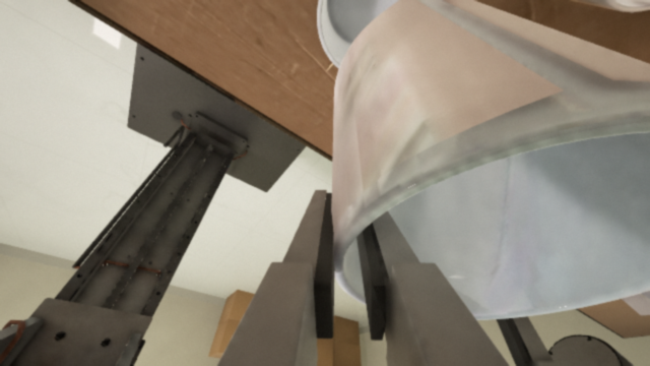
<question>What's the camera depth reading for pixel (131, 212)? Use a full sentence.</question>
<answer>Pixel (131, 212) sits 18.7 in from the camera.</answer>
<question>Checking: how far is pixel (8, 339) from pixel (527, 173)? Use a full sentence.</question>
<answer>From pixel (8, 339) to pixel (527, 173) it is 18.9 in.</answer>
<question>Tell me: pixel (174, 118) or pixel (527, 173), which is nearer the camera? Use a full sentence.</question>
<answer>Of pixel (174, 118) and pixel (527, 173), nearest the camera position is pixel (527, 173).</answer>
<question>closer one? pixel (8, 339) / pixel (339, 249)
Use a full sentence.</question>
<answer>Of pixel (8, 339) and pixel (339, 249), the lower depth value goes to pixel (339, 249).</answer>
